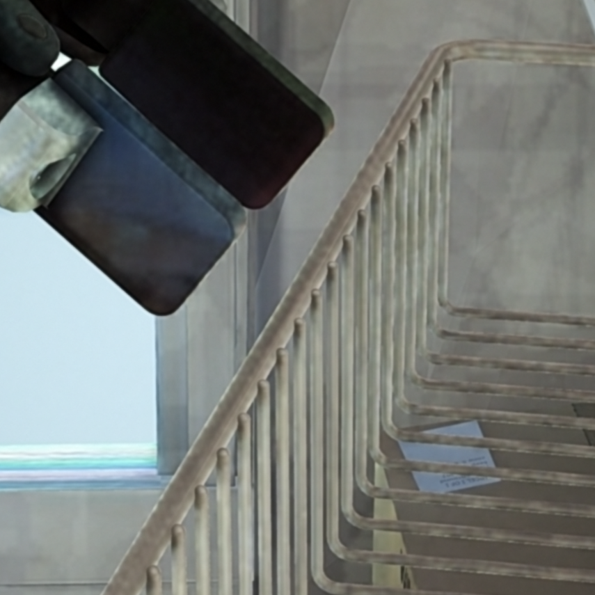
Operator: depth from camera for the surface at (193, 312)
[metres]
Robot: 1.941
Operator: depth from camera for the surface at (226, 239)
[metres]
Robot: 0.405
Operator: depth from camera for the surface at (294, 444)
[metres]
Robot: 0.486
